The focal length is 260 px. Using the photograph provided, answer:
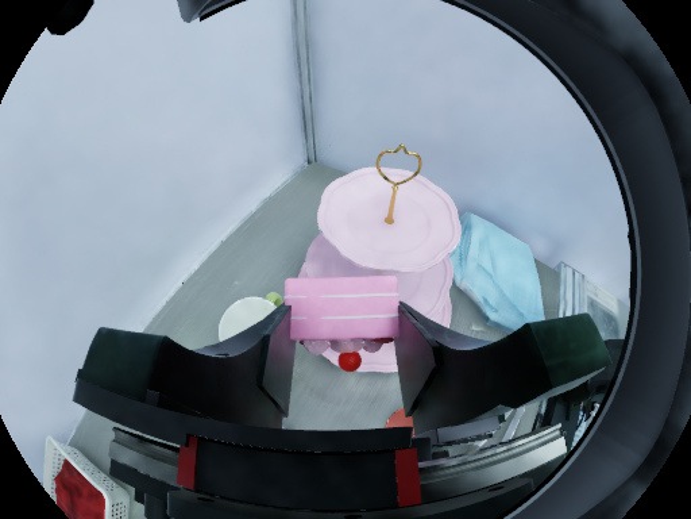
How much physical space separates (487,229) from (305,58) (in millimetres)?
558

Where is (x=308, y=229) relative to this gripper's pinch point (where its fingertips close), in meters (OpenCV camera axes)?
(-0.075, -0.084, 0.393)

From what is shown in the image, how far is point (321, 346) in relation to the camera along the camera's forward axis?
135 mm

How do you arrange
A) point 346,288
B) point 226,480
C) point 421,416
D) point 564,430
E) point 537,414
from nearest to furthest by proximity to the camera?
point 226,480, point 421,416, point 346,288, point 564,430, point 537,414

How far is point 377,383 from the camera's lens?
36.4 cm

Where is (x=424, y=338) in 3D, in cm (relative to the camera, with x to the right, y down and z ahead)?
(2.8, 2.8, 8.8)

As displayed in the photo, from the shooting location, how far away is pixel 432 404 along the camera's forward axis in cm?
8.4

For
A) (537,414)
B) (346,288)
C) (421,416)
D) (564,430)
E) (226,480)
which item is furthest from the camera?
(537,414)

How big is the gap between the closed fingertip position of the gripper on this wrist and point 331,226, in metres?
0.138

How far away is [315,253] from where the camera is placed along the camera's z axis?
1.213 ft

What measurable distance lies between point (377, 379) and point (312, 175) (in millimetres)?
503

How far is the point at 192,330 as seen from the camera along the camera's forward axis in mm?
404

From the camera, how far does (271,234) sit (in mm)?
530

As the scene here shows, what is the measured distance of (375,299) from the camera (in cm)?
13.4

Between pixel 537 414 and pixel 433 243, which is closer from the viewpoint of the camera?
pixel 433 243

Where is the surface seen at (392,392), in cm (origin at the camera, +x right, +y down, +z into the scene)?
(7.0, 20.1, 35.5)

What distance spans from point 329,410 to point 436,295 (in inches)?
8.91

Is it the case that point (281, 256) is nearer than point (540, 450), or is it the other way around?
point (540, 450)

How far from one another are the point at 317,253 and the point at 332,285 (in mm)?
239

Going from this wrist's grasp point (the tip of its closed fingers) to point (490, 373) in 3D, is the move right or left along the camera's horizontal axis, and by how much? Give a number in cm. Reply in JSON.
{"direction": "right", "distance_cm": 3.4}

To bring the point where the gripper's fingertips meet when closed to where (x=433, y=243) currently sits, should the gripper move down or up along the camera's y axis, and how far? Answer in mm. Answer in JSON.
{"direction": "up", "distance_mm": 37}

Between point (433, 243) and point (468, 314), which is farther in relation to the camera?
point (468, 314)

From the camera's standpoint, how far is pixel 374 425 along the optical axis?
0.327 m

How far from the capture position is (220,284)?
46.0 centimetres

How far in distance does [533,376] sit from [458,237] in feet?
0.789

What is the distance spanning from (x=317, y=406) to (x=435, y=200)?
1.074 feet

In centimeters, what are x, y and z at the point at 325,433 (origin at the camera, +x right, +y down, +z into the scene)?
(-0.2, 2.1, 2.6)
